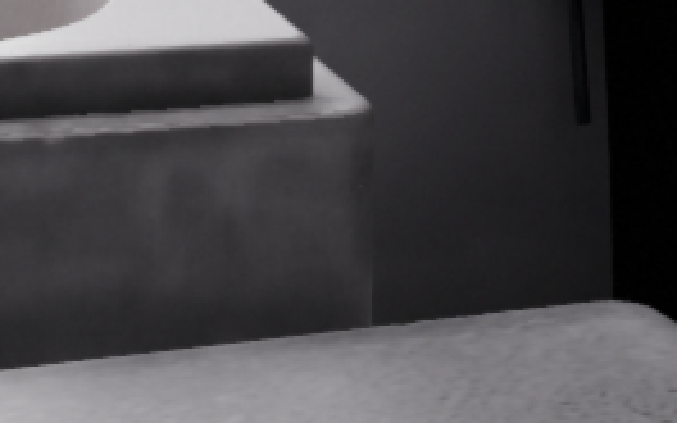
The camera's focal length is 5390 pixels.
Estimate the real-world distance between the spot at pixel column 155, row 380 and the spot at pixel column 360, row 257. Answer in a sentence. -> The distance separating the spot at pixel column 155, row 380 and the spot at pixel column 360, row 257 is roughly 6.7 centimeters.
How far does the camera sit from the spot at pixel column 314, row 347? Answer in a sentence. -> The distance from the camera to the spot at pixel column 314, row 347 is 96.4 centimeters.
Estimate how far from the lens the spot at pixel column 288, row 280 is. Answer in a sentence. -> From the lens, the spot at pixel column 288, row 280 is about 99.2 centimeters away.
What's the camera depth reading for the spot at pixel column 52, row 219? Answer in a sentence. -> Judging by eye, the spot at pixel column 52, row 219 is 97.5 centimeters from the camera.
